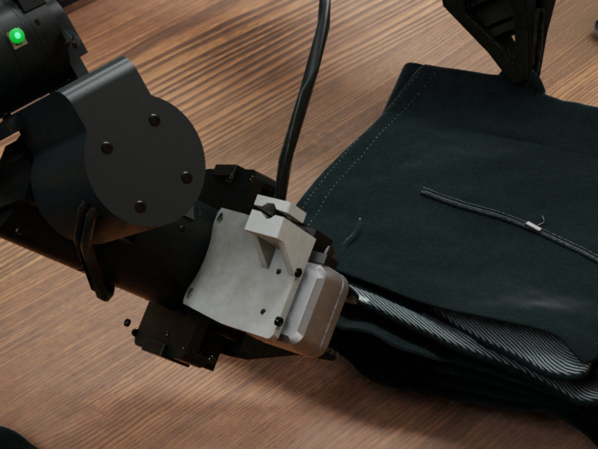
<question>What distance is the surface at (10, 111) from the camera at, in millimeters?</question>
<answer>The camera is 582 millimetres from the surface at (10, 111).</answer>
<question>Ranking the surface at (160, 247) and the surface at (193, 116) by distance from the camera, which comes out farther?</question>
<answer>That's the surface at (193, 116).</answer>
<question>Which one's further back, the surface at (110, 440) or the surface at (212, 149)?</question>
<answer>The surface at (212, 149), I'd say.</answer>
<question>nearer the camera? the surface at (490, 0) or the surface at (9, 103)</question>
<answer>That would be the surface at (9, 103).</answer>
